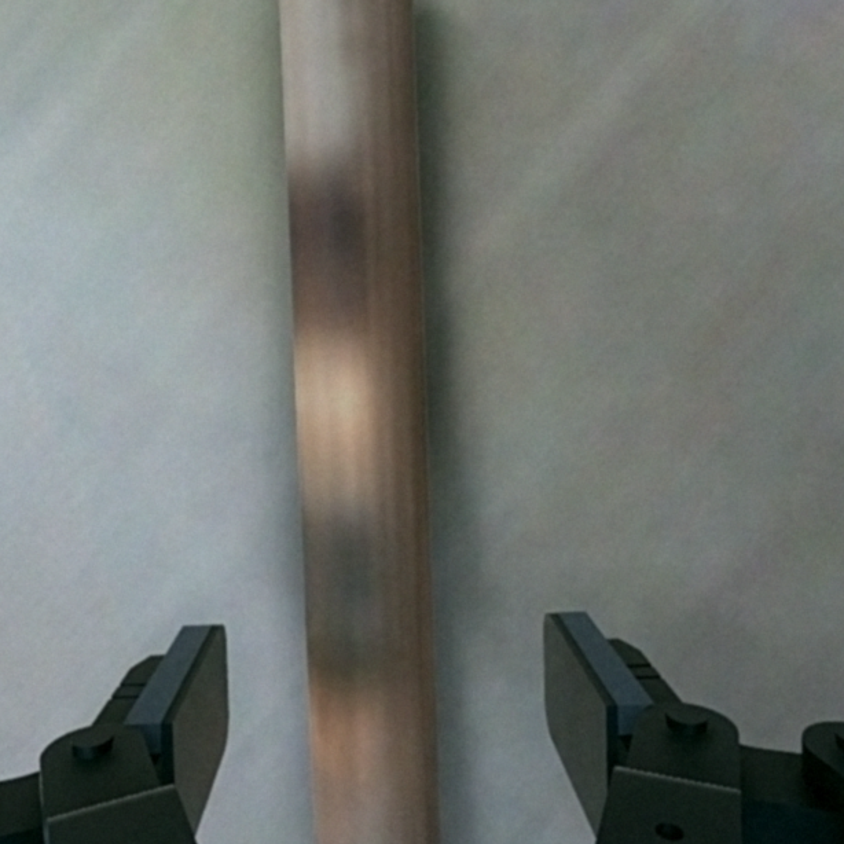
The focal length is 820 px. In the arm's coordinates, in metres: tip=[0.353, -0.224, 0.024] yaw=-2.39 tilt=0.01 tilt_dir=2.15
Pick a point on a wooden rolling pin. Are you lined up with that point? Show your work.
Wooden rolling pin: at (331, 19)
Where the gripper would land: (385, 641)
Error right in the picture ≈ -0.006 m
Error up in the picture ≈ 0.118 m
Picture right, in the arm's axes = (cos(yaw), sin(yaw)) = (cos(-2.39), sin(-2.39)) = (-0.731, -0.683)
Picture up, in the arm's axes = (-sin(yaw), cos(yaw)) = (0.683, -0.731)
Move = error right × picture right + error up × picture up = -0.006 × (-0.731, -0.683) + 0.118 × (0.683, -0.731) = (0.085, -0.082) m
Target = tip + move = (0.353, -0.224) + (0.085, -0.082) = (0.438, -0.306) m
Length of the move = √(0.085² + (-0.082)²) = 0.118 m
Lined up (within 0.02 m)? 0.118 ≥ 0.02, so no
